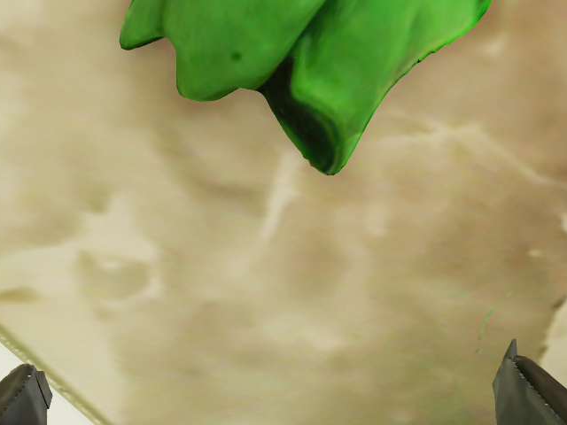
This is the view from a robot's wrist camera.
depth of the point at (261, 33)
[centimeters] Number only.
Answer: 20.5
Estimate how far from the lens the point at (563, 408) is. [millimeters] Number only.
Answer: 83
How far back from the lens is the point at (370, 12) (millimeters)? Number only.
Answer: 200
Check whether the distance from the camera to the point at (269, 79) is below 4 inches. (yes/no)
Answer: No.
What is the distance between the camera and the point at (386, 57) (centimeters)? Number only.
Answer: 20.7
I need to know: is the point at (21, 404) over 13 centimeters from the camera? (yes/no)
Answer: No.
